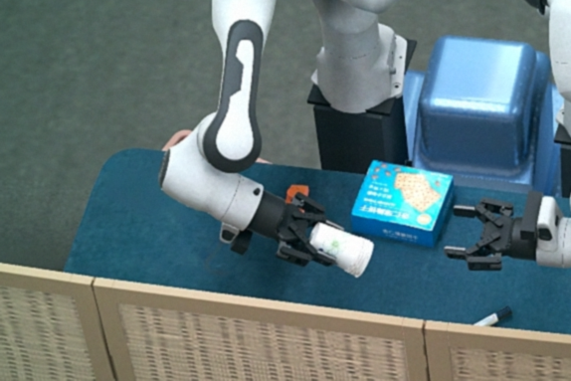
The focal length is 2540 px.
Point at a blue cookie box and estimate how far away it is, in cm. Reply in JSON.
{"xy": [392, 206], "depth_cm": 477.5}
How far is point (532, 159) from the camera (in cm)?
506.5
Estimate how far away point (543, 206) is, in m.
4.386
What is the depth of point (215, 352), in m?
3.602
